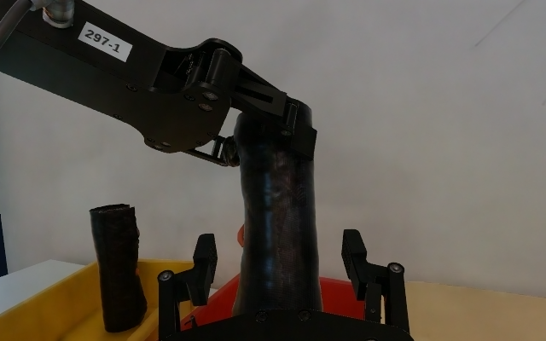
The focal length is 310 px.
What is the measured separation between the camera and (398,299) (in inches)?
4.99

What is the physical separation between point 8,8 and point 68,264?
69.9 centimetres

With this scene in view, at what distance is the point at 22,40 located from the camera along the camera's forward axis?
11.5cm

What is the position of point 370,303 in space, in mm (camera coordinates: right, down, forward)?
(40, 55, 128)

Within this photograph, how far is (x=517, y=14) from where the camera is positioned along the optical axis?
337mm

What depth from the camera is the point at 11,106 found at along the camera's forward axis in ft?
2.288

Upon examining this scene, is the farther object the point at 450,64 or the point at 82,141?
the point at 82,141

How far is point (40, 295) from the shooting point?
37.7 centimetres

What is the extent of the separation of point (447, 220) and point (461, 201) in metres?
0.028

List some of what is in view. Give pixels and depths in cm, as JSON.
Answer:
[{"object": "black roll", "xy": [115, 292], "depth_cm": 40.1}]

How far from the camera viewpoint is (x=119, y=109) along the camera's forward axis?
153 millimetres

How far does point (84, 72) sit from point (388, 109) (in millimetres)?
352

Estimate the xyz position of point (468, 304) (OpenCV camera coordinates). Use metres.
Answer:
(0.214, 0.147, 0.341)

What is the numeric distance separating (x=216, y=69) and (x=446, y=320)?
37.4cm

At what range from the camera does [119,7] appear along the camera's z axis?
1.799ft

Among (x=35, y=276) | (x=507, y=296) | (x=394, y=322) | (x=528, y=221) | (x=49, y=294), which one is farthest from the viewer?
(x=35, y=276)

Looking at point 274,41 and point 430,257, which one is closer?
point 430,257

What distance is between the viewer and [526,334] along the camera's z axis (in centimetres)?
32.0
